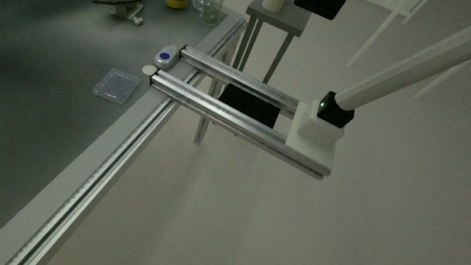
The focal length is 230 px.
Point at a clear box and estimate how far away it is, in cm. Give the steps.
Location: (120, 89)
Edge pixels: (102, 80), (131, 91)
Size in the image = √((131 - 102)² + (91 - 80)²) = 31 px
Actual size ≈ 5.7 cm
Distance from the camera = focal length × actual size / size in the image = 230 × 5.7 / 31 = 42.3 cm
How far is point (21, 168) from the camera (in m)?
0.310
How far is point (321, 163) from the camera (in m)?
0.378
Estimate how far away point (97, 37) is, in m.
0.504
